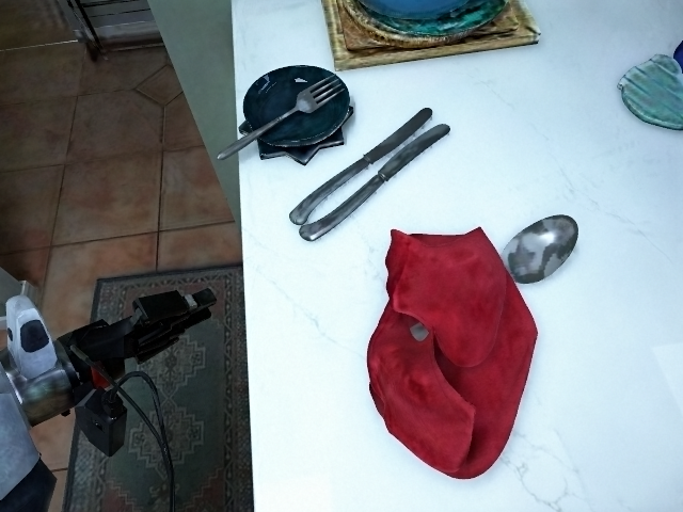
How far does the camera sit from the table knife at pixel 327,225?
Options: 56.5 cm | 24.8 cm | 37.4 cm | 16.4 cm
56.5 cm
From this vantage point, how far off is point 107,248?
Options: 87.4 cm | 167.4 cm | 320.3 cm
167.4 cm
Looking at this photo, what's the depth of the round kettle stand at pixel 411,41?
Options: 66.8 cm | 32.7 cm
66.8 cm
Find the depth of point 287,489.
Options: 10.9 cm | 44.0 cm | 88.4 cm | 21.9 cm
44.0 cm
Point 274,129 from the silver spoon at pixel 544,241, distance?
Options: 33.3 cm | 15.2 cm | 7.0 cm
33.3 cm
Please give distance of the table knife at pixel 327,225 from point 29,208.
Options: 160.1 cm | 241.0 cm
160.1 cm
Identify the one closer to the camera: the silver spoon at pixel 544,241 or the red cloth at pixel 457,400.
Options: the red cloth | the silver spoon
the red cloth
